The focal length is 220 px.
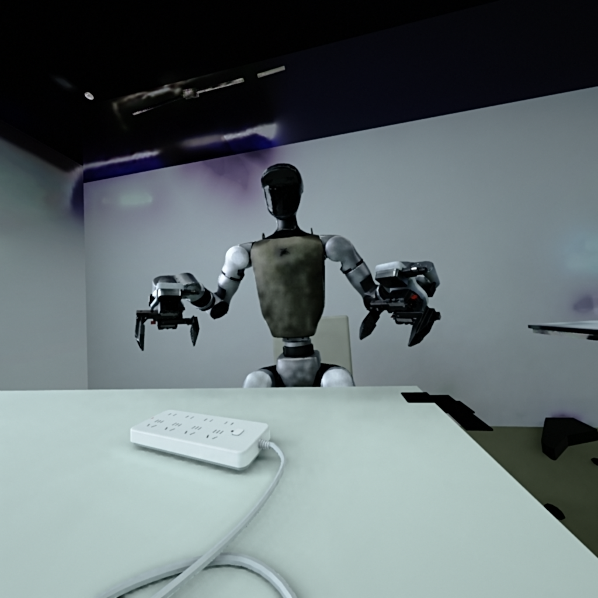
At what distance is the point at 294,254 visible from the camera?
57.5 cm

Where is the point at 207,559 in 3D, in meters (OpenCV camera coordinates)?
(-0.067, 0.191, 0.160)

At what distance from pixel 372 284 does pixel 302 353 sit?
0.931ft

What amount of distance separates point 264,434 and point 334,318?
2.805ft

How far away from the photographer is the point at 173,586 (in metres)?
0.146

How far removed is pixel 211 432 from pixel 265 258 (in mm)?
411

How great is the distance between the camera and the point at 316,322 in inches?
24.13

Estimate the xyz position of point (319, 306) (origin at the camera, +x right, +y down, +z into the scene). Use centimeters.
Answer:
(5.8, 2.0, 60.5)

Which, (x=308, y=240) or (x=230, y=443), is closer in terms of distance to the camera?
(x=230, y=443)

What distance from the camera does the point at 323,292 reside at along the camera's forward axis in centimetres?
61.6

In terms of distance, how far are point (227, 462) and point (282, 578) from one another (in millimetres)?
134

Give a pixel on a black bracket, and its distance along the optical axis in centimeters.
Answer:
(458, 412), 40.0 centimeters

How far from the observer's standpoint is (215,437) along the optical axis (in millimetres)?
293

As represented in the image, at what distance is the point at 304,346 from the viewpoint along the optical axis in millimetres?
644

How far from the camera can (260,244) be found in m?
0.607

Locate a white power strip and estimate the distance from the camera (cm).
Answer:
(174, 433), 31.1 cm

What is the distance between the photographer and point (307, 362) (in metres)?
0.623

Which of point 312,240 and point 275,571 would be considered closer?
point 275,571

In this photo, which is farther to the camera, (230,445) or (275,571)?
(230,445)
